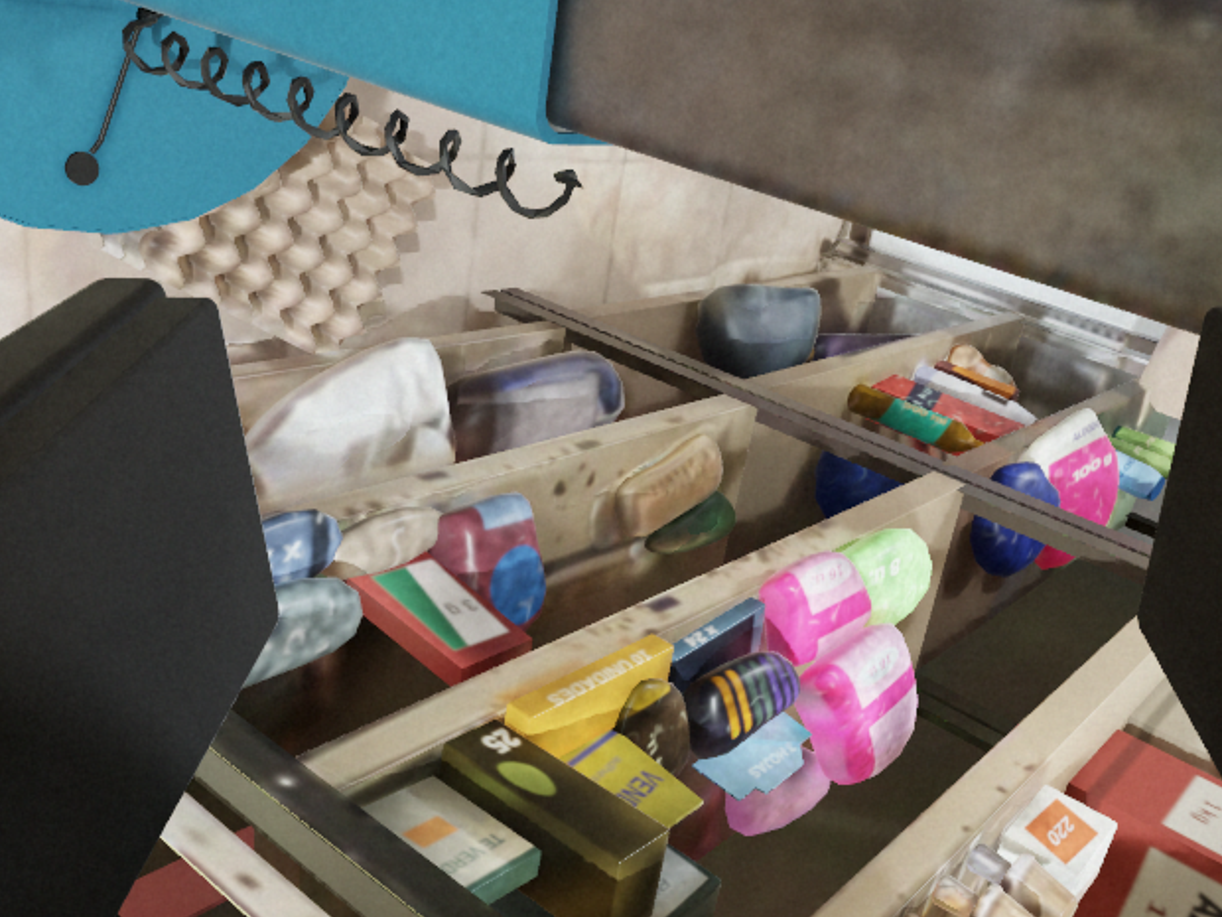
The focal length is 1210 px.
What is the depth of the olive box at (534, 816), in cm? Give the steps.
True size ≈ 17.9 cm
Endpoints: (441, 750), (654, 903)
Size in pixels = √((654 - 441)² + (903 - 750)²) = 262 px
Distance = focal length · true size / size in pixels = 1210 · 17.9 / 262 = 82.7 cm
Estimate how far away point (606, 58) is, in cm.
62.9
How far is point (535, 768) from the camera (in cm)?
82.9
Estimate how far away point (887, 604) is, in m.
1.213
